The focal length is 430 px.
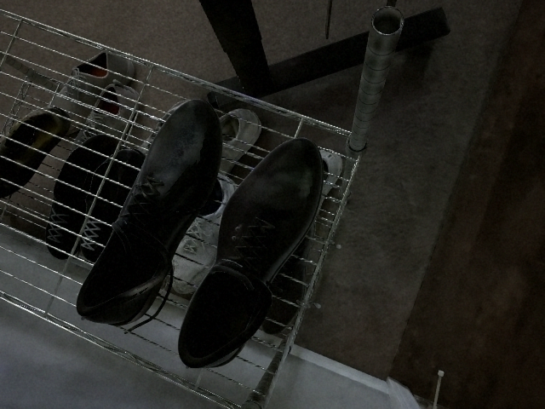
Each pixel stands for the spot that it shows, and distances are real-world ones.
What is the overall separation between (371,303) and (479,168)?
45.4cm

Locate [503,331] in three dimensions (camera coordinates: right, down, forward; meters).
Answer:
(0.575, 0.317, 1.077)

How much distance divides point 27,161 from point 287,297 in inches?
28.54

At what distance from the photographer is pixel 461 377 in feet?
3.530

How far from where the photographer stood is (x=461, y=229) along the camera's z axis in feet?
3.676

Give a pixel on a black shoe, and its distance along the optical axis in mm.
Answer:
(281,209), 514 mm

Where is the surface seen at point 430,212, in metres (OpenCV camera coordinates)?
(0.412, 0.021, 1.128)

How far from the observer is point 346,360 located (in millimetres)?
1108

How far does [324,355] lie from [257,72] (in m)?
0.737

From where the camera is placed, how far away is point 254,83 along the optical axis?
1.117 meters

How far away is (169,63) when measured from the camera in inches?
50.28

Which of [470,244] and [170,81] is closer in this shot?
[470,244]

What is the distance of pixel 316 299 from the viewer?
1137 millimetres

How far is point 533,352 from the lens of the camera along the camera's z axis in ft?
3.485

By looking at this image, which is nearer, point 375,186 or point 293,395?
point 293,395

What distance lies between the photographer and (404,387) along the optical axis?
1.075m

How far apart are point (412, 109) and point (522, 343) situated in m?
0.653

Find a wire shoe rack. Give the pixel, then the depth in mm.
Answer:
(372, 82), 365 mm

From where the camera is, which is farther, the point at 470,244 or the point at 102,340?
the point at 470,244
